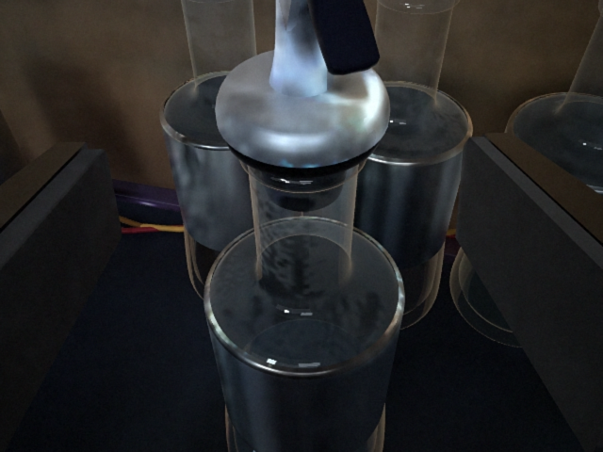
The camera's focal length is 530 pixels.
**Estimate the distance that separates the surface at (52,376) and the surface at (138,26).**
Approx. 0.17 m.

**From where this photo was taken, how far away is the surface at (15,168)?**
Approx. 0.25 m.

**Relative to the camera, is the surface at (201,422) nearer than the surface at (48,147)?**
Yes.

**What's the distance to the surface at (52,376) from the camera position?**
Approx. 0.24 m.

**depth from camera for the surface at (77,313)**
Approx. 0.06 m.

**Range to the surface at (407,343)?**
Approx. 0.25 m.

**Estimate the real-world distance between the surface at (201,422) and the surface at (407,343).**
Approx. 0.10 m.

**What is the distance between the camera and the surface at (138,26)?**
Approx. 0.26 m.

